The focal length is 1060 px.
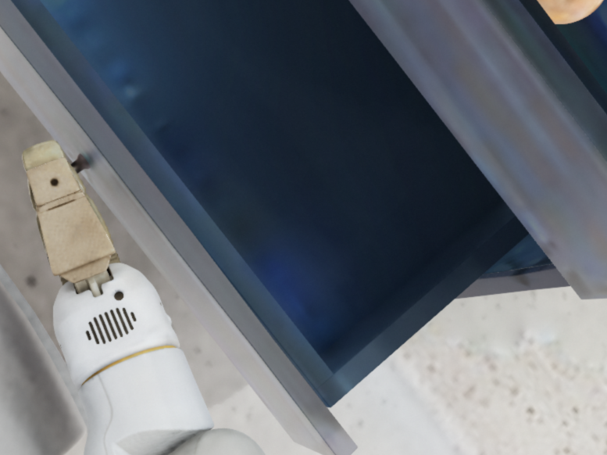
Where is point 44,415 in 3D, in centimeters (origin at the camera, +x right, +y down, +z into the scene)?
(-22.4, 16.3, 91.8)

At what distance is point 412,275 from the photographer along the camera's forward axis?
0.914m

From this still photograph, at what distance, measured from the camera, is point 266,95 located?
0.899m

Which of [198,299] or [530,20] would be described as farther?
[198,299]

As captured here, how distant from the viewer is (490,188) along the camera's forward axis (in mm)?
941

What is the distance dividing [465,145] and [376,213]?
8.61 inches

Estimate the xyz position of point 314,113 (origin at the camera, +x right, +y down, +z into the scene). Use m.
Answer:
(0.009, -0.097, 0.908)

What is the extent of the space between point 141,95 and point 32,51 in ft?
0.465

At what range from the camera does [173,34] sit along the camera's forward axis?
34.84 inches

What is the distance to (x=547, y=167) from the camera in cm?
63.5

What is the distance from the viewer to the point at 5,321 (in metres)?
0.927

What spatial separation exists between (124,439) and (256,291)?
0.145m

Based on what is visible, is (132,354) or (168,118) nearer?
(132,354)

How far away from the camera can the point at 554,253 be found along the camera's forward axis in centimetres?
70.1

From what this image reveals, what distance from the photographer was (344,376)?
79.0 cm

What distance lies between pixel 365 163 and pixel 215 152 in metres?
0.132

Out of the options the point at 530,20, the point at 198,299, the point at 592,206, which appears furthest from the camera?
the point at 198,299

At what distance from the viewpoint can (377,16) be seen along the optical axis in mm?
683

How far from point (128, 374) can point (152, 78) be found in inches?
10.68

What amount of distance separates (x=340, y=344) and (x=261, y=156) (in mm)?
171

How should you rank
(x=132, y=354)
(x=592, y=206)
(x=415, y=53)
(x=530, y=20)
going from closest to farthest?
(x=530, y=20)
(x=592, y=206)
(x=415, y=53)
(x=132, y=354)

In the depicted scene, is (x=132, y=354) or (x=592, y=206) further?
(x=132, y=354)

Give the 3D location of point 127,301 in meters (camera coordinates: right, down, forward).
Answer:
(-0.122, 0.051, 0.735)
